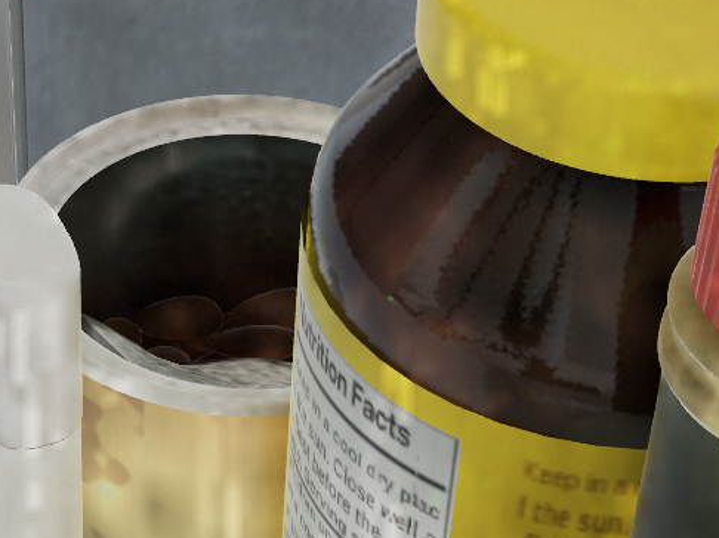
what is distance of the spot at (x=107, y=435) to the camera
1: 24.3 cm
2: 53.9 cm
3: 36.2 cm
3
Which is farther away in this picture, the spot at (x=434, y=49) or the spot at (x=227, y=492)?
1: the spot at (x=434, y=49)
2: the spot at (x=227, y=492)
2
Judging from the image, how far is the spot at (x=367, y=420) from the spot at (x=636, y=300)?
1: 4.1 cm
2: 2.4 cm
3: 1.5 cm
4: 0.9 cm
1
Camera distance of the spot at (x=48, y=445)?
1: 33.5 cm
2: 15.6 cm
1
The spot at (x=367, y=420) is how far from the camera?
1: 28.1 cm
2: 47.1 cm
1
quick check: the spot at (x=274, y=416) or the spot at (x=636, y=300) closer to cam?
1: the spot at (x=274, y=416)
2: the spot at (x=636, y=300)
2
